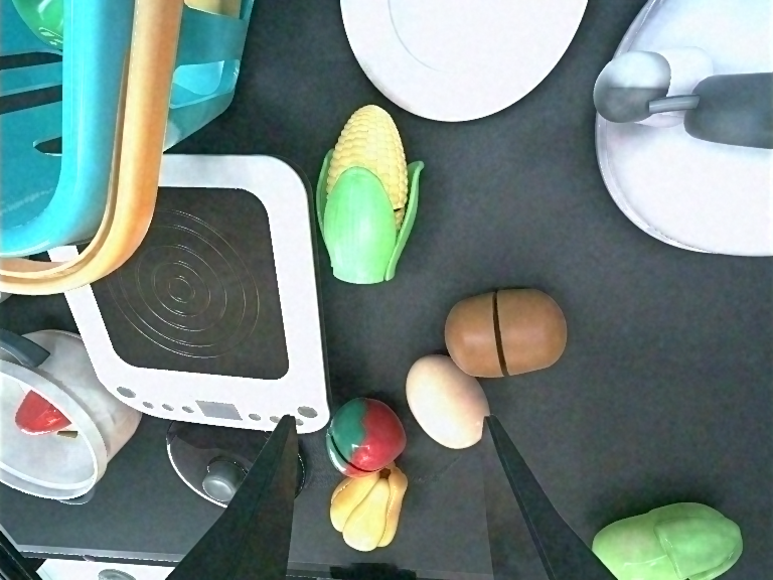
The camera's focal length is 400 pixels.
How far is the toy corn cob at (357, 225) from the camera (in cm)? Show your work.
Actual size ≈ 3.3 cm
Edges: (324, 225), (396, 225)
Apparent size = 396 - 324 = 72 px
Distance from the camera = focal length × actual size / apparent size = 400 × 3.3 / 72 = 18.3 cm
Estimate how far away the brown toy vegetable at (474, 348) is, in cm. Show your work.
Actual size ≈ 4.0 cm
Edges: (468, 298), (478, 376)
Apparent size = √((478 - 468)² + (376 - 298)²) = 79 px
Distance from the camera = focal length × actual size / apparent size = 400 × 4.0 / 79 = 20.3 cm
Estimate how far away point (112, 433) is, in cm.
27.4
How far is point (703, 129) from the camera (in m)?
0.114
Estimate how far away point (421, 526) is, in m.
0.327
